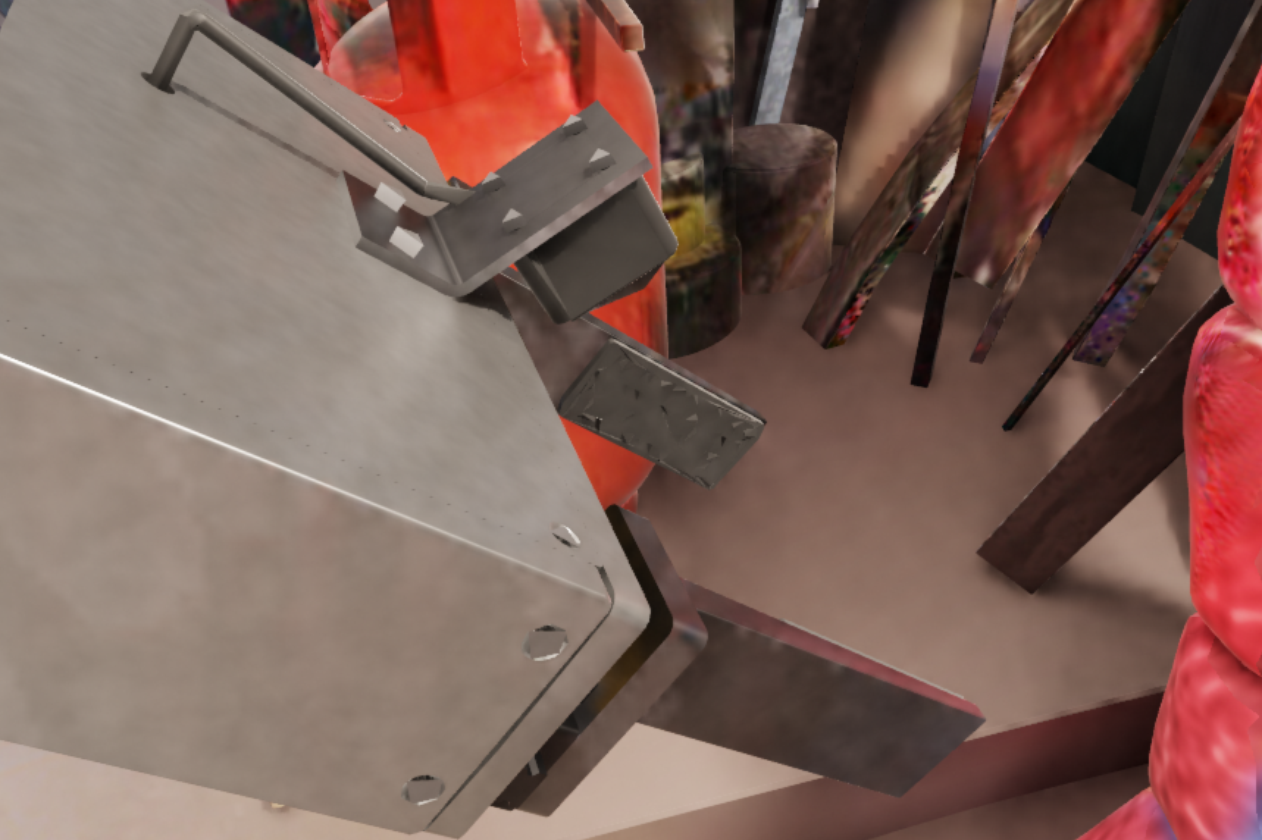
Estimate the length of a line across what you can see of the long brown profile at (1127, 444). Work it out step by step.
True size ≈ 6.0 cm
Opposite edges: (1098, 417), (1159, 474)
Size in pixels = √((1159 − 1098)² + (474 − 417)²) = 83 px
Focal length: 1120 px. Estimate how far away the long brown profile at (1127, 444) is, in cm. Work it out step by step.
Depth = focal length × true size ÷ size in pixels = 1120 × 6.0 ÷ 83 = 81.0 cm
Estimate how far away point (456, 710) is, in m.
0.131
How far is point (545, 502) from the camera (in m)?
0.136
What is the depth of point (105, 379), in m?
0.099
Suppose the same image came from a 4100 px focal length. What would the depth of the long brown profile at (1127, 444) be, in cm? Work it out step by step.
Depth = focal length × true size ÷ size in pixels = 4100 × 6.0 ÷ 83 = 296.4 cm
